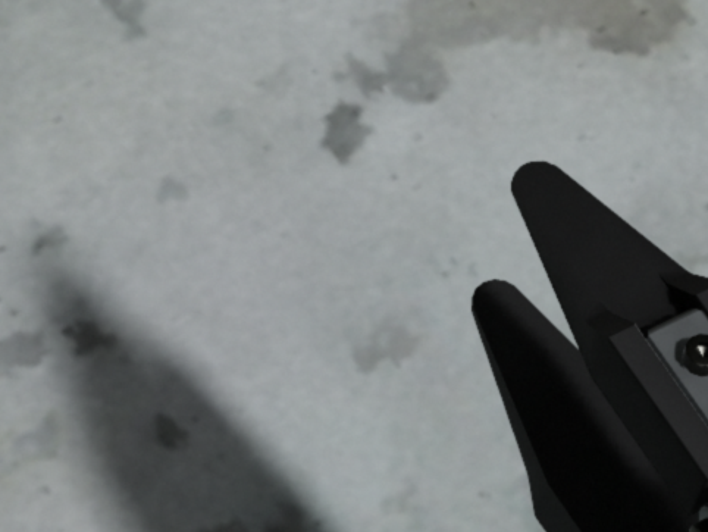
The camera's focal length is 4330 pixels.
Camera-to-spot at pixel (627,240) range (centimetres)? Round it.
Somewhere near 63 centimeters.
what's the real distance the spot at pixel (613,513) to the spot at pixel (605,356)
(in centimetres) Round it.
That's roughly 5 centimeters.
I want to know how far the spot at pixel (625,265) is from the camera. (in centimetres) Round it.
It's about 63 centimeters away.
